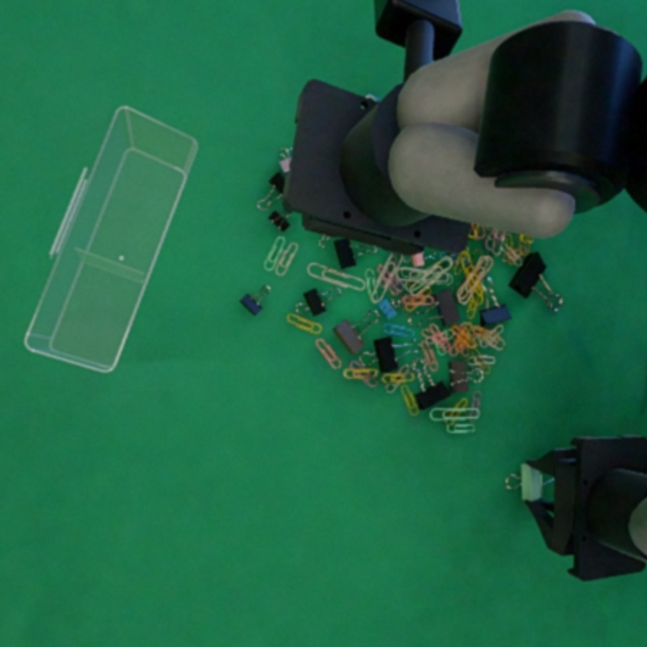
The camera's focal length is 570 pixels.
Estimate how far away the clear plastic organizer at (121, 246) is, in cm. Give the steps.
Physical size ≈ 16.2 cm
Opposite edges: (63, 360), (154, 119)
Size in the image = √((154 − 63)² + (360 − 119)²) = 258 px
Depth = focal length × physical size / size in the image = 570 × 16.2 / 258 = 35.8 cm
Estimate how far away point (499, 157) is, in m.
0.20
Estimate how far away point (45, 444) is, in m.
0.37
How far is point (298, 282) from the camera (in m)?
0.43
